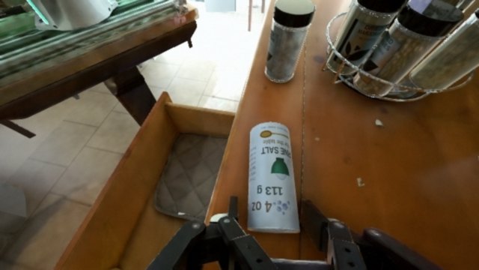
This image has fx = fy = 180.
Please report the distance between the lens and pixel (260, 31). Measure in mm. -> The depth is 330 mm.
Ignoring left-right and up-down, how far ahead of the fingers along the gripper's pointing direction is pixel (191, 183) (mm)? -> 253 mm from the fingertips.
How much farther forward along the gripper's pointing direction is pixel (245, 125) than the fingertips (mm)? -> Looks like 60 mm.
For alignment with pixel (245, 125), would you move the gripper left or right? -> From what I can see, left.
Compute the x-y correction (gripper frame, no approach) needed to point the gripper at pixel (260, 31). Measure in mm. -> Move 15 mm right and 246 mm up.
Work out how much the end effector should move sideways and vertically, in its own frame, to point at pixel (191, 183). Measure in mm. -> You'd move 137 mm left and 68 mm down.
